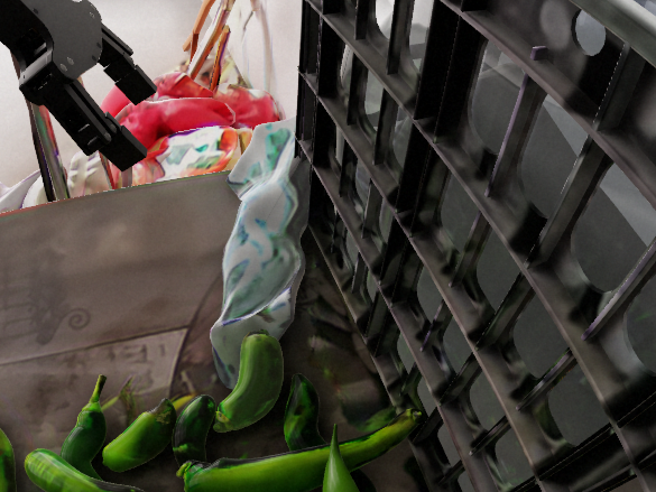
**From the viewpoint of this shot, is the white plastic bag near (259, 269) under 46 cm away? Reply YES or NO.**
YES.

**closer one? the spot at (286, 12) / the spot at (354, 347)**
The spot at (354, 347).

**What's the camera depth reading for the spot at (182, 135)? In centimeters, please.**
Approx. 148.1 cm.

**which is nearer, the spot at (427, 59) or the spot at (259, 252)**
The spot at (427, 59).

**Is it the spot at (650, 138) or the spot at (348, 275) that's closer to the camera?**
The spot at (650, 138).

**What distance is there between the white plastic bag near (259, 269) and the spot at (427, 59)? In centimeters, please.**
Approx. 20.3 cm.

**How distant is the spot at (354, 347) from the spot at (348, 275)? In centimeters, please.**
Approx. 4.9 cm.

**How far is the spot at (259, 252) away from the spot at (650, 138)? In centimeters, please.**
Approx. 28.0 cm.

